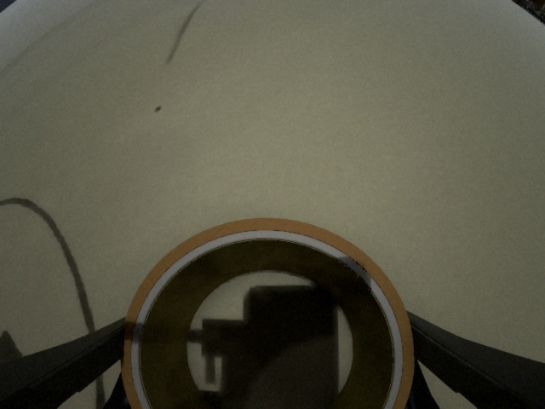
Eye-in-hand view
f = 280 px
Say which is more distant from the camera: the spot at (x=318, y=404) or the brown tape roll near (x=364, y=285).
spot at (x=318, y=404)
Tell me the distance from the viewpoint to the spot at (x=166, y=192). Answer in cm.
14.6
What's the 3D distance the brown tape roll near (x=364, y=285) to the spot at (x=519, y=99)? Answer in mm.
270
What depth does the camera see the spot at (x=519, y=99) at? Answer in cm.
18.1
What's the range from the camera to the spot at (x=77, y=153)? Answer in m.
0.162
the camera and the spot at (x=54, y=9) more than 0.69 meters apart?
No
